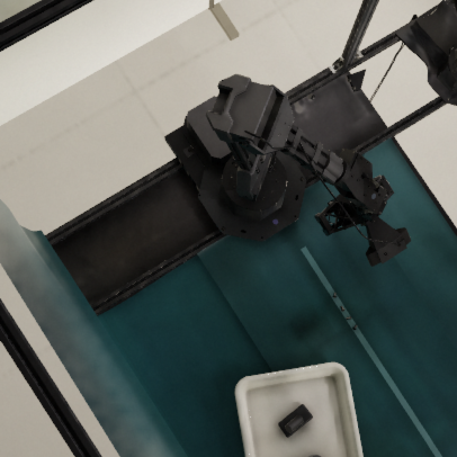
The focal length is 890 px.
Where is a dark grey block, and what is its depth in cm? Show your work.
Position in the image: (294, 420)
Edge pixels: (282, 431), (308, 410)
Span in pixels = sqrt((308 - 282)^2 + (431 - 410)^2) = 33 px
Real span: about 6.4 cm
Depth = focal length * real span / span in pixels = 890 * 6.4 / 33 = 172.6 cm
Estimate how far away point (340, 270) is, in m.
1.80
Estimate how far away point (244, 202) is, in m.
1.69
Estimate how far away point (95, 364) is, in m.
1.26
